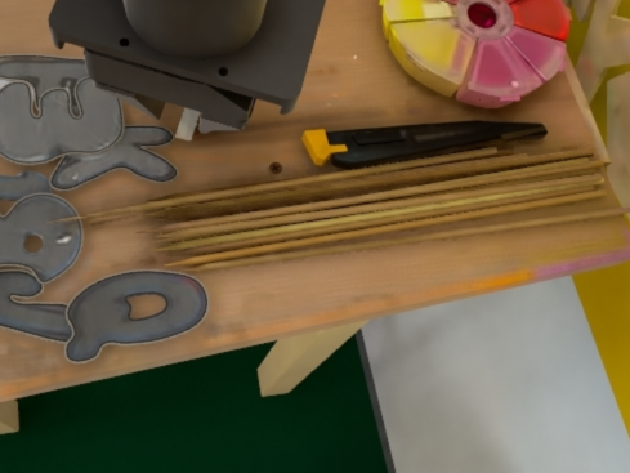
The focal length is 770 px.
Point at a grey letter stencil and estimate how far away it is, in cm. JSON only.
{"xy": [94, 315], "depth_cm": 35.9}
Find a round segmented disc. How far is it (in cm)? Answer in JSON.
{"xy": [482, 28], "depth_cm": 42.0}
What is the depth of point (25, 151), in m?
0.39
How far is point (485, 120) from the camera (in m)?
0.41
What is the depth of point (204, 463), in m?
1.04
